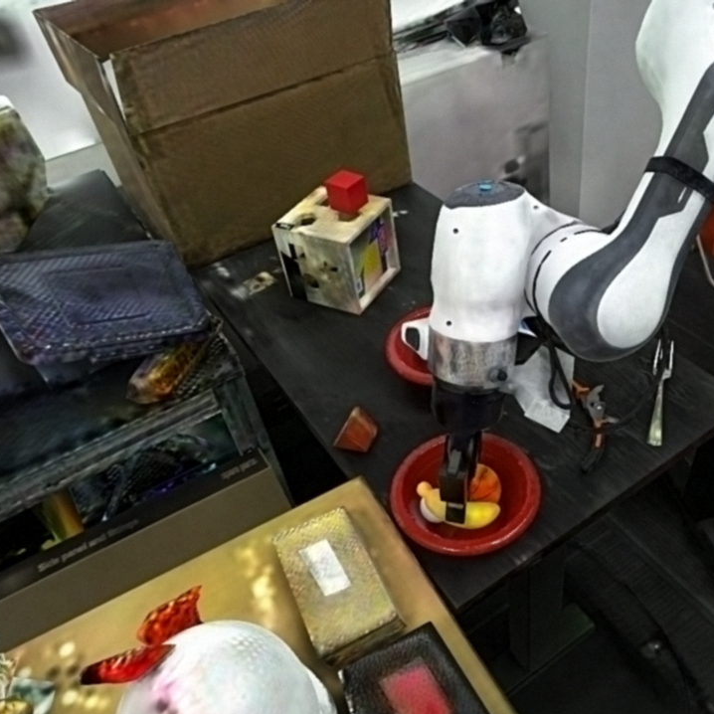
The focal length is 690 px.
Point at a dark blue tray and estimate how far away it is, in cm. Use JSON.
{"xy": [49, 323], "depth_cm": 90.6}
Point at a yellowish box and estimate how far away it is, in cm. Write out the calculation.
Location: (322, 593)
Edges: (303, 523), (365, 648)
Span in pixels = sqrt((365 - 303)^2 + (648 - 523)^2) = 140 px
True span: about 15.7 cm
Distance = focal length * true span / span in pixels = 690 * 15.7 / 140 = 77.4 cm
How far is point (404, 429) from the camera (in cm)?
95.3
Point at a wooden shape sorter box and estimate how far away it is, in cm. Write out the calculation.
Location: (370, 267)
Edges: (274, 238), (399, 260)
Span in pixels = sqrt((399 - 274)^2 + (260 - 238)^2) = 127 px
True span: about 22.0 cm
Distance = focal length * true span / span in pixels = 690 * 22.0 / 127 = 119.5 cm
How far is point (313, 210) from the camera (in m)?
1.13
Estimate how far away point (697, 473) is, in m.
1.47
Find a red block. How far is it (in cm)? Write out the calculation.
Location: (353, 188)
Edges: (328, 197), (365, 188)
Span in pixels = sqrt((365 - 328)^2 + (197 - 188)^2) = 38 px
True span: about 6.2 cm
Distance = focal length * true span / span in pixels = 690 * 6.2 / 38 = 112.6 cm
